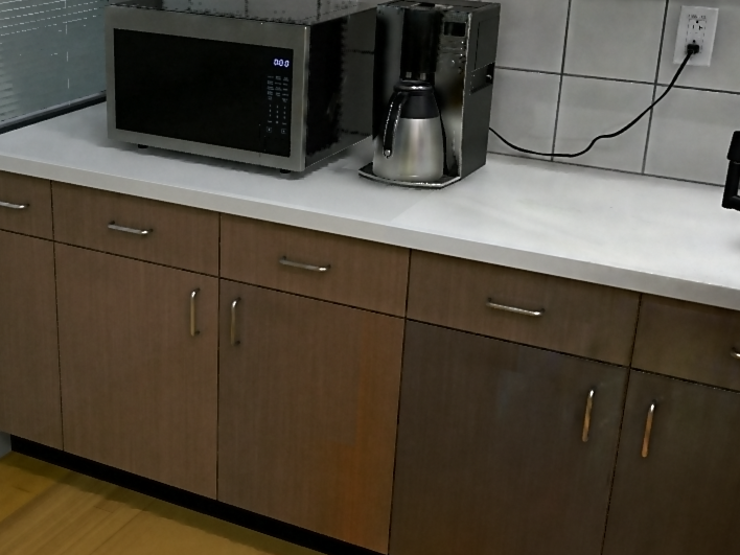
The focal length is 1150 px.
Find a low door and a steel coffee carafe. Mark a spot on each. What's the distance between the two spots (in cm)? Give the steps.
Low door: at (279, 451), depth: about 253.4 cm
Steel coffee carafe: at (416, 128), depth: about 239.0 cm
Offset in the image plane: about 74.7 cm
Depth offset = 253.4 - 239.0 = 14.4 cm
Total distance = sqrt(offset in the image plane^2 + depth offset^2) = sqrt(74.7^2 + 14.4^2) = 76.1 cm
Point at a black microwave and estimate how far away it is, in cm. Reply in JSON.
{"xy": [268, 53], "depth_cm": 239.0}
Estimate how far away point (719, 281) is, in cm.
194.4
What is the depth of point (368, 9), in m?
2.575
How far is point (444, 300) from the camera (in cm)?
222.1
